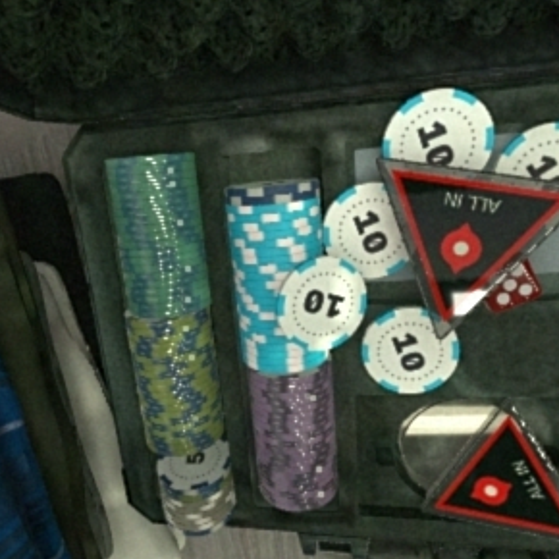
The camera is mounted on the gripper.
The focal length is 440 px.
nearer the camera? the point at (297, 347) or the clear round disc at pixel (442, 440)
point at (297, 347)

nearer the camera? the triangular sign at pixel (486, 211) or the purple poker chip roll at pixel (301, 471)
triangular sign

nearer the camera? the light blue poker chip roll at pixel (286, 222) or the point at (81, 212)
light blue poker chip roll at pixel (286, 222)

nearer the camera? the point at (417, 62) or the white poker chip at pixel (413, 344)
point at (417, 62)

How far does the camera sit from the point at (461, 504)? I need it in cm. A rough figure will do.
21

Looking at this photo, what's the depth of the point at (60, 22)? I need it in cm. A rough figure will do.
13

